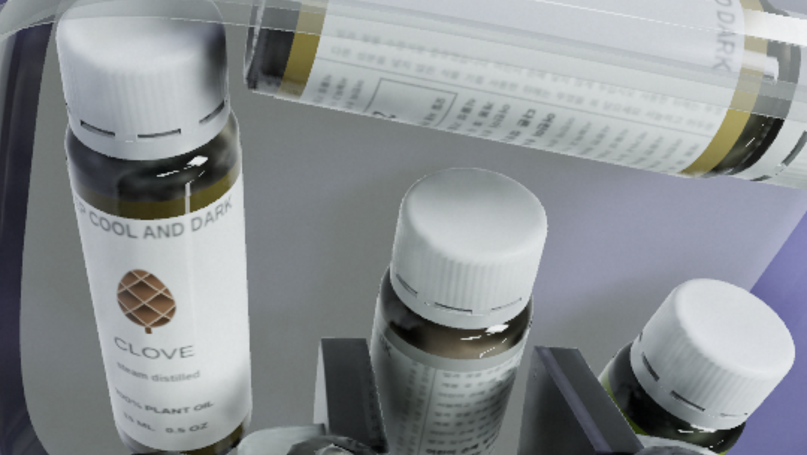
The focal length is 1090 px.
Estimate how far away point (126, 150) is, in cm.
13.7
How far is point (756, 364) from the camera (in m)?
0.164
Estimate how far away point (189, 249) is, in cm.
14.8
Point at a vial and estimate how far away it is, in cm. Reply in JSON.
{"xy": [144, 247], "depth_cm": 14.6}
